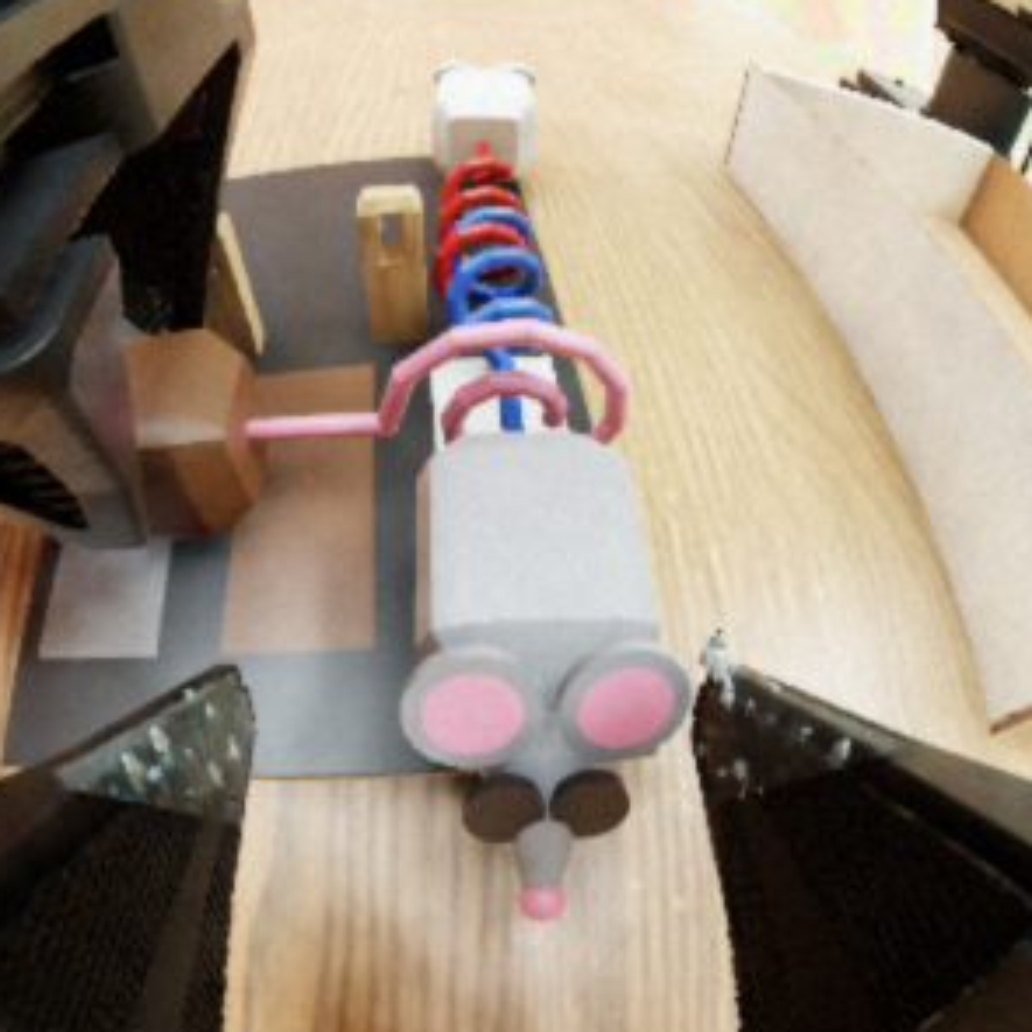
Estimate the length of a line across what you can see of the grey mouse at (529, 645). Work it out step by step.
Real size ≈ 6.9 cm
Edges: (469, 434), (584, 839)
Apparent size = sqrt((584 - 469)^2 + (839 - 434)^2) = 421 px
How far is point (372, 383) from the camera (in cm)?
16.7
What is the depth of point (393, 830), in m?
0.120
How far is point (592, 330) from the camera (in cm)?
18.2
